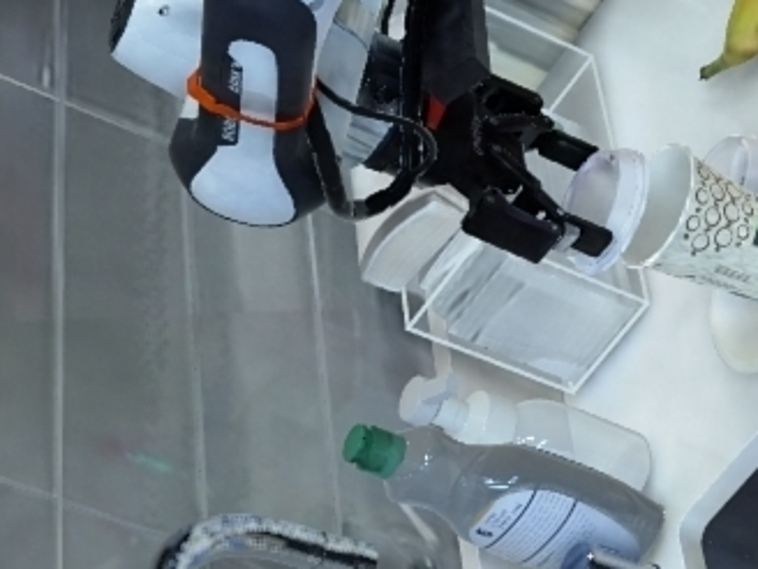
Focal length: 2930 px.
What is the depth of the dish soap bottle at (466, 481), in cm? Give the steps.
Actual span: about 22.8 cm
Edge pixels: (346, 437), (649, 550)
Span in the image = sqrt((649 - 346)^2 + (550 - 437)^2) = 323 px
Depth = focal length * actual span / span in the image = 2930 * 22.8 / 323 = 206.8 cm
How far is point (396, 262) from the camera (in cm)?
207.8
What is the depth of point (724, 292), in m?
2.026
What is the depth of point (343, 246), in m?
2.206
